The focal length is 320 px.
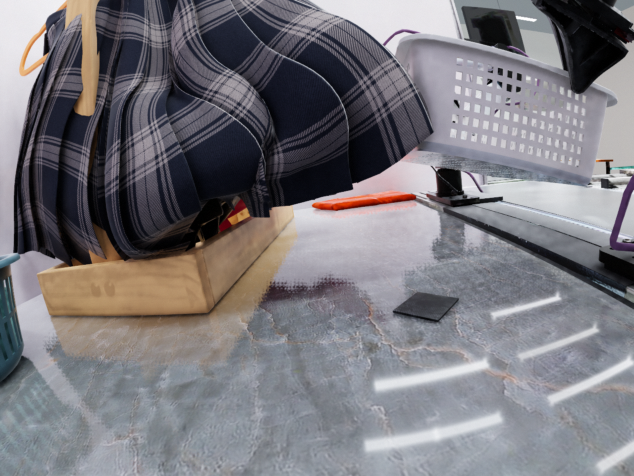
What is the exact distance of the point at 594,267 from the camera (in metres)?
0.207

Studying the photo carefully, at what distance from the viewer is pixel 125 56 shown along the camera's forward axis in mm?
226

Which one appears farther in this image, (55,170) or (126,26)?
(55,170)

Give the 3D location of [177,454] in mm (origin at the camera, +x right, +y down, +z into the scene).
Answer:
(-60, 94, 105)

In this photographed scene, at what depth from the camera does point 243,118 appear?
0.212 meters

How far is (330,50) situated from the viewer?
0.693 feet

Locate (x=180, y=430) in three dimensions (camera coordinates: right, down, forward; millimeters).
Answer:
(-65, 91, 121)

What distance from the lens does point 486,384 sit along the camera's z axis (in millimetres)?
124

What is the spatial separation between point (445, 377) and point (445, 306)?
0.077 m

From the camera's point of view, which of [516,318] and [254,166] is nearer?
[516,318]

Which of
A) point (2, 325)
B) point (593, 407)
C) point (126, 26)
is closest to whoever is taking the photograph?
point (593, 407)

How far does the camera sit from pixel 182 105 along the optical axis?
208 mm

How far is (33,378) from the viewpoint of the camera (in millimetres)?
155

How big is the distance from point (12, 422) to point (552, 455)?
0.275m

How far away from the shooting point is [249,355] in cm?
18.8

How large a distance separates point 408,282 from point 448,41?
0.220m

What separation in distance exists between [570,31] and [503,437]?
284mm

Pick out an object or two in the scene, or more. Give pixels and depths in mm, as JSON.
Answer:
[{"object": "small dark grey tile", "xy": [435, 306], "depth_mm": 210}, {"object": "light grey plastic basket", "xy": [439, 57], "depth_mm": 242}, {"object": "orange hanger", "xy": [35, 65], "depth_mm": 297}, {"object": "orange cloth", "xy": [343, 202], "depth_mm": 835}, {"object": "navy plaid skirt", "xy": [339, 89], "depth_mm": 216}, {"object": "teal plastic basket", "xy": [6, 268], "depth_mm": 166}]
